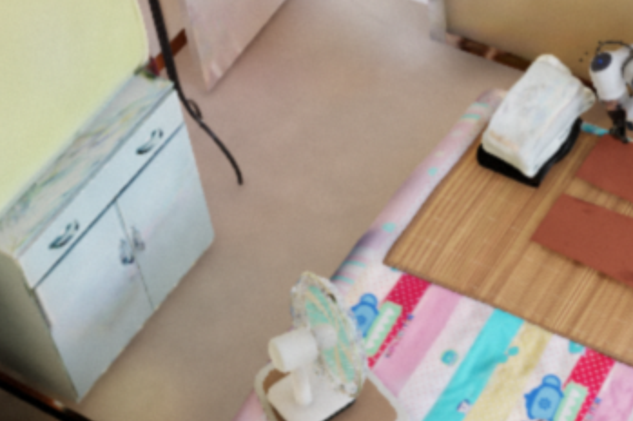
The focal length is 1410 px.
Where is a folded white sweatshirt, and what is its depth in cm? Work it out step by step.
Pixel: (545, 113)
Endpoints: (502, 150), (567, 72)
Apparent size = √((567 - 502)² + (150 - 72)²) = 102 px
Physical size ≈ 32.8 cm
Depth = focal length × physical size / apparent size = 1410 × 32.8 / 102 = 453.4 cm
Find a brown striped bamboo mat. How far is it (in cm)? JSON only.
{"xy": [530, 283], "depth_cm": 410.1}
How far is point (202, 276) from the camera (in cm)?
492.5
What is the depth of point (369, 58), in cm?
555.4
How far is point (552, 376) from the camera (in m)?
3.89
